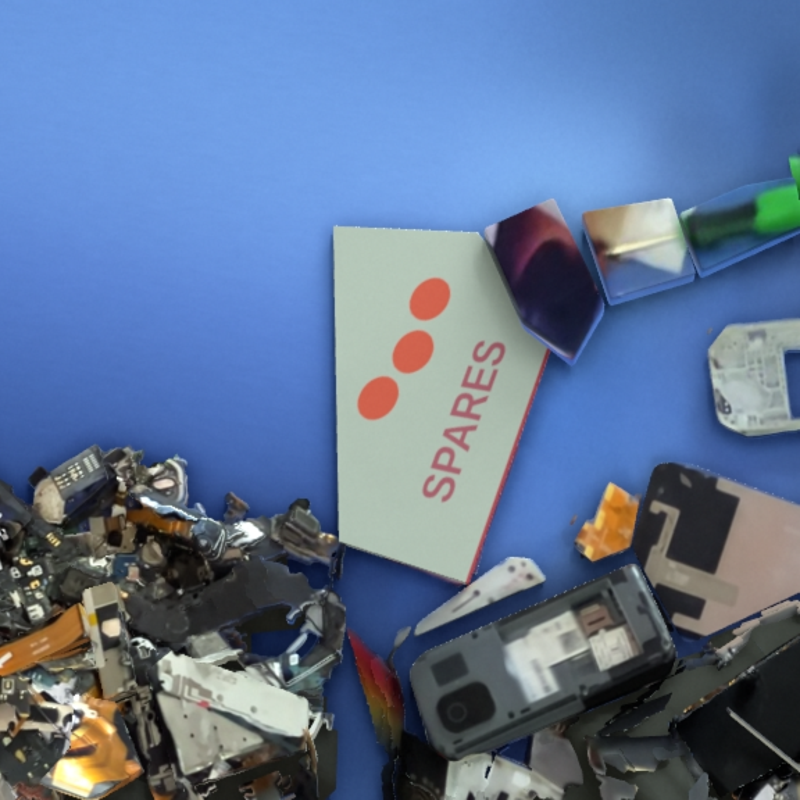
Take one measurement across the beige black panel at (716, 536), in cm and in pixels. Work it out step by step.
True span ≈ 7.2 cm
Opposite edges: (716, 473), (716, 630)
Span in the image = 630 - 473 = 157 px
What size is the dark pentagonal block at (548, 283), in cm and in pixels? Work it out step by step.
True span ≈ 7.3 cm
Opposite edges: (515, 215), (581, 352)
Span in the image = sqrt((581 - 515)^2 + (352 - 215)^2) = 152 px
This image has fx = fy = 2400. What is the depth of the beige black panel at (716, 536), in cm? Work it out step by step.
Distance from the camera = focal length * true span / span in the image = 2400 * 7.2 / 157 = 110.1 cm
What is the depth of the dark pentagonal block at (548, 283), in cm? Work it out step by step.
Distance from the camera = focal length * true span / span in the image = 2400 * 7.3 / 152 = 115.3 cm
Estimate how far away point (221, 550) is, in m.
1.084
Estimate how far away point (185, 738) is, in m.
1.044
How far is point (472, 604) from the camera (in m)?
1.086
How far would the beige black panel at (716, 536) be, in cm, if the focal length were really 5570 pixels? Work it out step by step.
Distance from the camera = focal length * true span / span in the image = 5570 * 7.2 / 157 = 255.4 cm
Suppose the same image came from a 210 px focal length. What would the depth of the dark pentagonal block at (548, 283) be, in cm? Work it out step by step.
Distance from the camera = focal length * true span / span in the image = 210 * 7.3 / 152 = 10.1 cm
